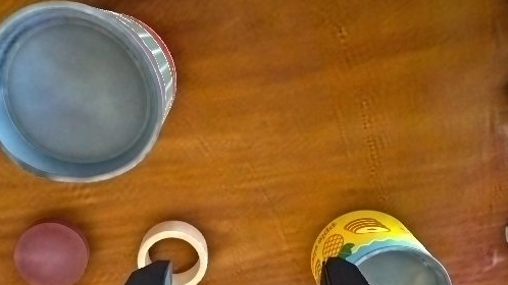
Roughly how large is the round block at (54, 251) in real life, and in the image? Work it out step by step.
Real span ≈ 4.2 cm
Opposite edges: (25, 280), (78, 228)
Span in pixels = sqrt((78 - 25)^2 + (280 - 228)^2) = 74 px
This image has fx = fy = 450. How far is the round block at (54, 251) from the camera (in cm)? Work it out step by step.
Distance from the camera = focal length * real span / span in pixels = 450 * 4.2 / 74 = 25.5 cm
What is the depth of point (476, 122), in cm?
26.5
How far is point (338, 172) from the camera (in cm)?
26.9
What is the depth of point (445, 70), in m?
0.253
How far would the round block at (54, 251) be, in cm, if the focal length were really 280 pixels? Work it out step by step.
Distance from the camera = focal length * real span / span in pixels = 280 * 4.2 / 74 = 15.9 cm
